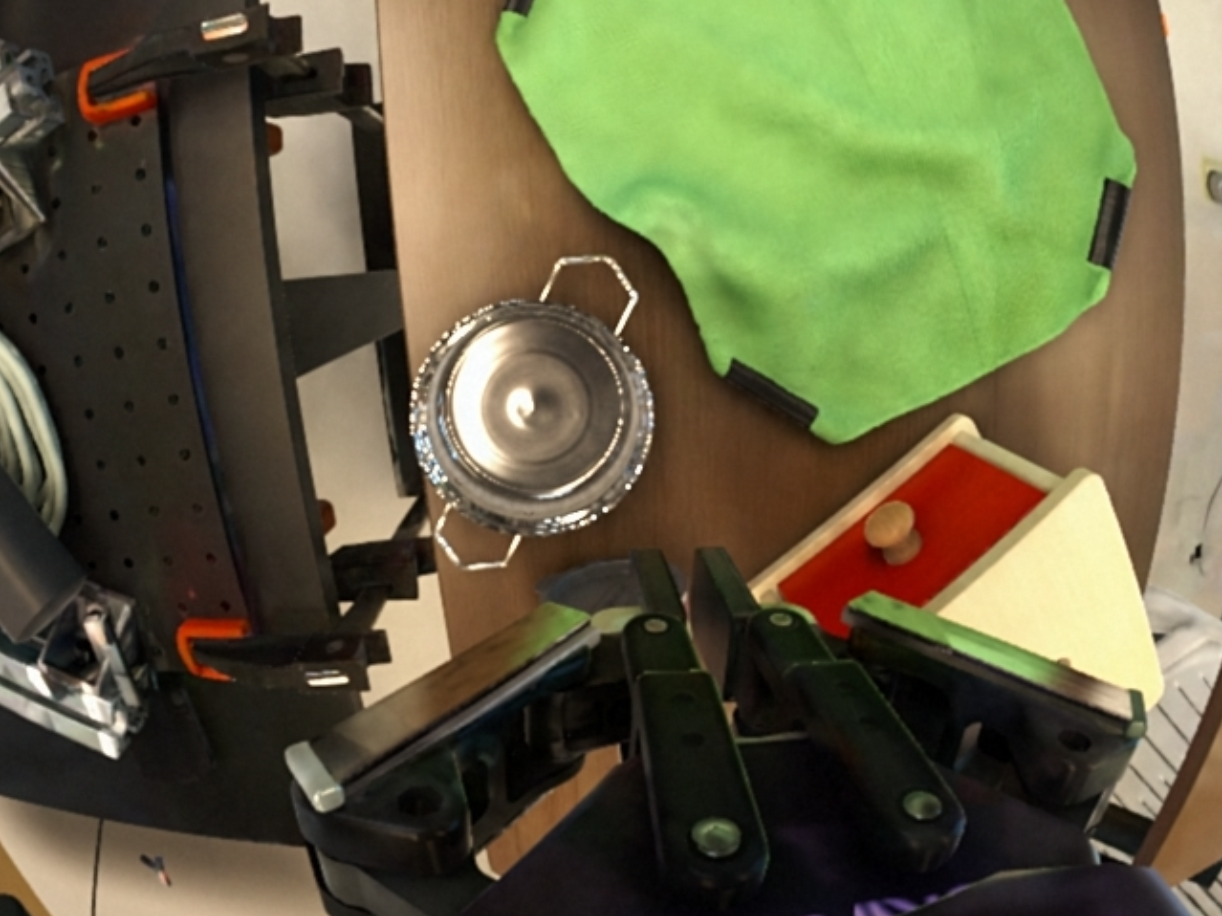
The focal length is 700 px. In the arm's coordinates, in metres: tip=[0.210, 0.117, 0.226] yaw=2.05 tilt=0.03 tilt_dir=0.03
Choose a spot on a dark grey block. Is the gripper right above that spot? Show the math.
Dark grey block: pixel (16, 580)
Going straight down, the gripper lands at: (621, 435)
Error right in the picture: about -0.262 m
Error up in the picture: about -0.038 m
Picture right, in the arm's axes = (cos(yaw), sin(yaw)) = (cos(2.05), sin(2.05)) = (-0.461, 0.887)
Picture up, in the arm's axes = (-sin(yaw), cos(yaw)) = (-0.887, -0.461)
Move = error right * picture right + error up * picture up = -0.262 * (-0.461, 0.887) + (-0.038) * (-0.887, -0.461) = (0.154, -0.215) m
Target = tip + move = (0.210, 0.117) + (0.154, -0.215) = (0.364, -0.098) m
Distance to move = sqrt(0.154^2 + (-0.215)^2) = 0.264 m
Lined up (within 0.02 m)? 0.264 >= 0.02, so no
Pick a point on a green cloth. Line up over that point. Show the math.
Green cloth: pixel (679, 52)
Going straight down, the gripper lands at: (621, 435)
Error right in the picture: about 0.025 m
Error up in the picture: about 0.171 m
Picture right, in the arm's axes = (cos(yaw), sin(yaw)) = (cos(2.05), sin(2.05)) = (-0.461, 0.887)
Picture up, in the arm's axes = (-sin(yaw), cos(yaw)) = (-0.887, -0.461)
Move = error right * picture right + error up * picture up = 0.025 * (-0.461, 0.887) + 0.171 * (-0.887, -0.461) = (-0.163, -0.057) m
Target = tip + move = (0.210, 0.117) + (-0.163, -0.057) = (0.047, 0.060) m
Distance to move = sqrt((-0.163)^2 + (-0.057)^2) = 0.173 m
Lined up before the move (within 0.02 m)? 0.173 >= 0.02, so no
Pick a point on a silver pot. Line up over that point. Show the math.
Silver pot: pixel (482, 410)
Going straight down, the gripper lands at: (621, 435)
Error right in the picture: about -0.062 m
Error up in the picture: about 0.011 m
Picture right, in the arm's axes = (cos(yaw), sin(yaw)) = (cos(2.05), sin(2.05)) = (-0.461, 0.887)
Picture up, in the arm's axes = (-sin(yaw), cos(yaw)) = (-0.887, -0.461)
Move = error right * picture right + error up * picture up = -0.062 * (-0.461, 0.887) + 0.011 * (-0.887, -0.461) = (0.019, -0.060) m
Target = tip + move = (0.210, 0.117) + (0.019, -0.060) = (0.229, 0.057) m
Distance to move = sqrt(0.019^2 + (-0.060)^2) = 0.063 m
Lined up before the move (within 0.02 m)? 0.063 >= 0.02, so no
